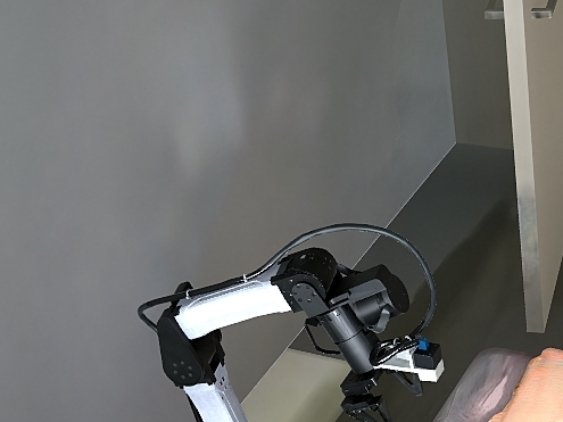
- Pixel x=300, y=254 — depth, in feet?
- 6.4 ft.
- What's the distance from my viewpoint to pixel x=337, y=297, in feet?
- 6.3 ft.
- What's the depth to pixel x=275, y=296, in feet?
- 6.4 ft.
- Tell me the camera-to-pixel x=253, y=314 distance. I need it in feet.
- 6.5 ft.
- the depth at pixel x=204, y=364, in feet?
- 6.7 ft.
